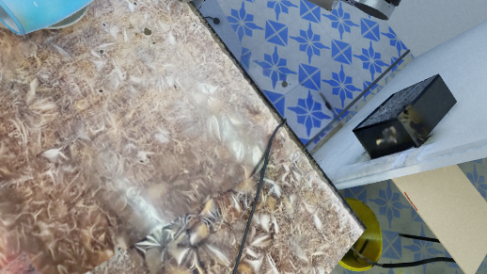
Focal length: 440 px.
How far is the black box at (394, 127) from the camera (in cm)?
133.3
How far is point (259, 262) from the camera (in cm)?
79.6
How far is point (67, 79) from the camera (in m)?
0.787
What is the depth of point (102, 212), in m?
0.730
